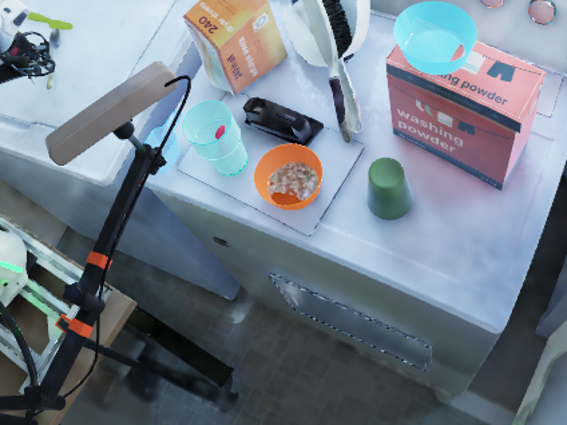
Input: Compute the depth of the blue bowl near (427, 28) in camera coordinates.
A) 1337 mm B) 915 mm
Output: B
Input: the depth at the red-orange detergent box near (494, 83)?
A) 857 mm B) 1436 mm C) 2406 mm D) 512 mm
Output: A
Input: How far does the hand brush near (318, 0) lie from the point of view of this shot?
A) 2024 mm B) 6744 mm C) 3695 mm D) 1109 mm
Output: D
